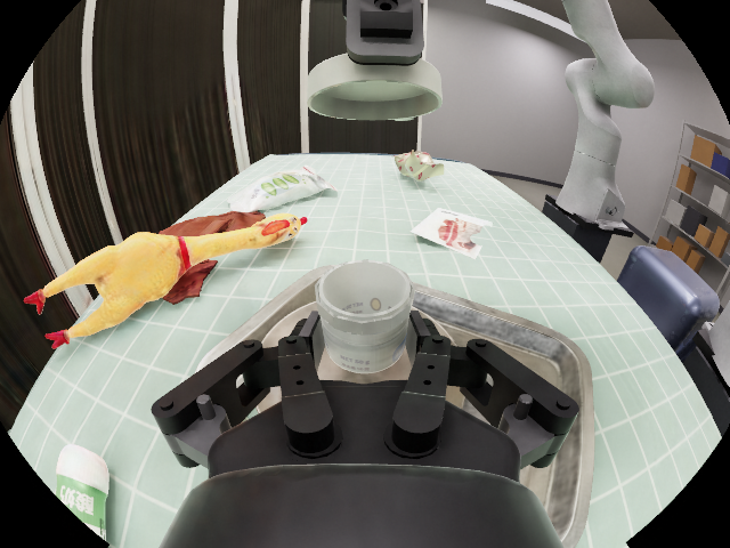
From where this photo was taken, how far away is the white jar at (x=372, y=333)? Round it. Don't use digits.
twelve centimetres
Can you tell me whether the white picture card at (x=443, y=227) or the white snack bag at (x=291, y=185) is closer to the camera?
the white picture card
When you look at this picture and think about how far things are from the camera, which would you say is nearer, the rubber chicken at (x=155, y=265) or pixel (x=302, y=515)?
pixel (x=302, y=515)
which one closer to camera, pixel (x=326, y=123) or the gold packet at (x=424, y=166)?
the gold packet at (x=424, y=166)
